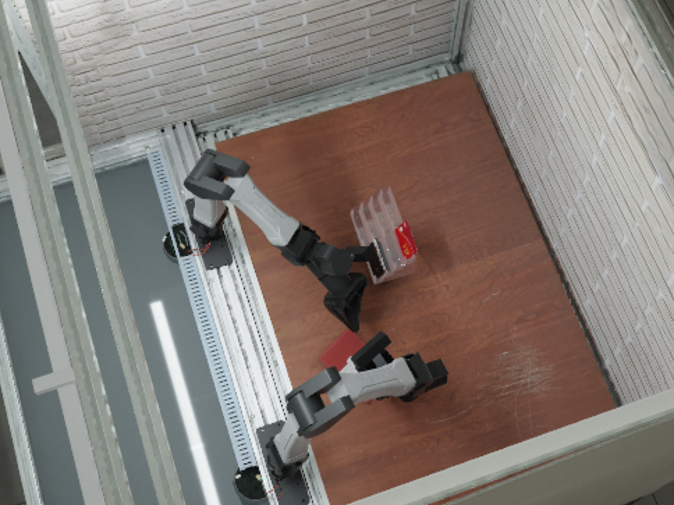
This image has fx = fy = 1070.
**Can you tell how far the clear plastic holder located at [380, 221] is from the camera?
[A] 25.92 meters
[B] 5.58 meters
[C] 2.59 meters
[D] 12.03 meters**
[C] 2.59 meters

**Can you tell how far point [557, 131] is from the camera?
[A] 4.37 meters
[B] 2.34 meters
[C] 1.25 meters**
[B] 2.34 meters

**Can you tell how far point [641, 348] is from the camera?
[A] 2.26 meters
[B] 4.70 meters
[C] 1.08 meters
[D] 0.52 meters**
[A] 2.26 meters

**Can you tell how far point [507, 404] is from the camera?
[A] 0.53 meters
[B] 0.25 meters
[C] 1.14 meters
[D] 2.46 meters**
[D] 2.46 meters

